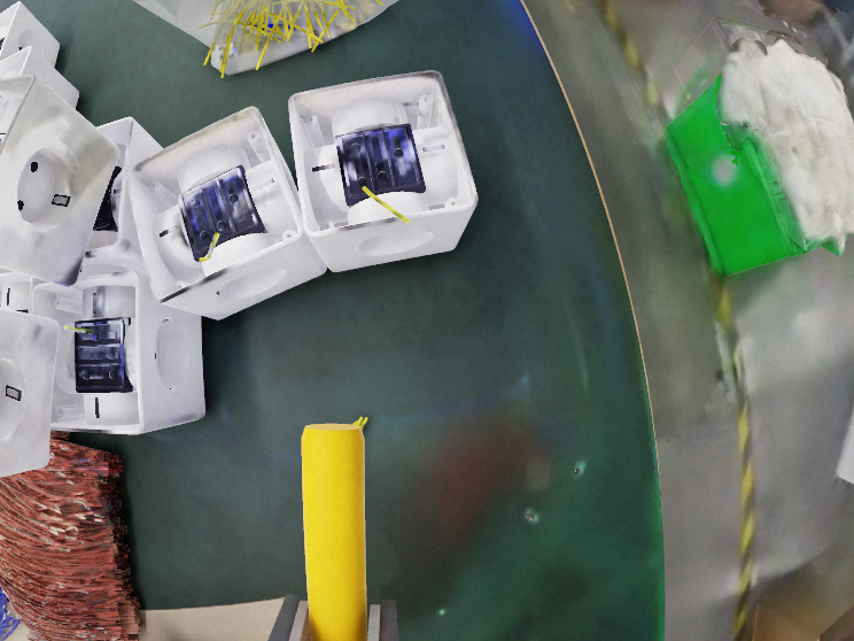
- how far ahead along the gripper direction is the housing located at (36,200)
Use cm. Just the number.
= 6.0
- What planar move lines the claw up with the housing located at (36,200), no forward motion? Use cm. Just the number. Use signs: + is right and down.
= (-15.1, -13.9)
